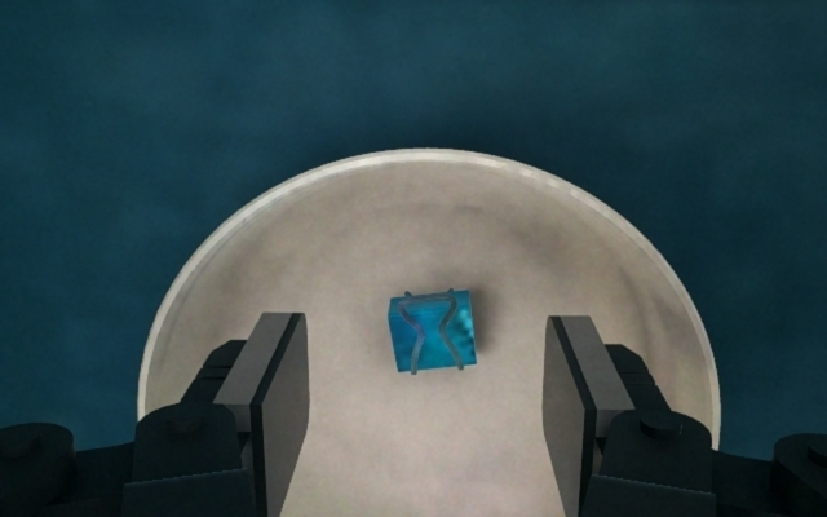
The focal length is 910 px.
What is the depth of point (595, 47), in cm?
21.6
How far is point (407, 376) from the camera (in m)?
0.238
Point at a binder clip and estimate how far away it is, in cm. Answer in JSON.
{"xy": [434, 344], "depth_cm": 22.2}
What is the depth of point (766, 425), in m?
0.245
